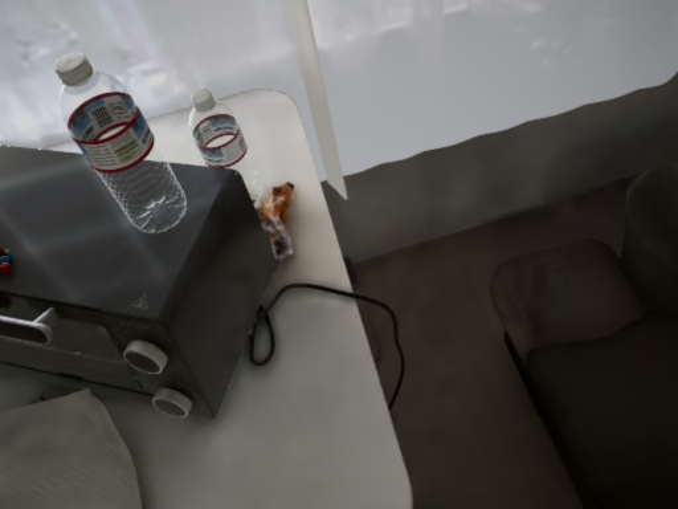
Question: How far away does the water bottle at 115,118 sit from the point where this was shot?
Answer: 52.2 centimetres

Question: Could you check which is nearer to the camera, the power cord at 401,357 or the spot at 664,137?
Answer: The power cord at 401,357

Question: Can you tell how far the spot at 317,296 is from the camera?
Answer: 80.3 centimetres

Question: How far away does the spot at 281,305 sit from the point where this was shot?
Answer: 80.3 centimetres

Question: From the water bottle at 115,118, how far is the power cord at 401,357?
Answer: 59.4 centimetres

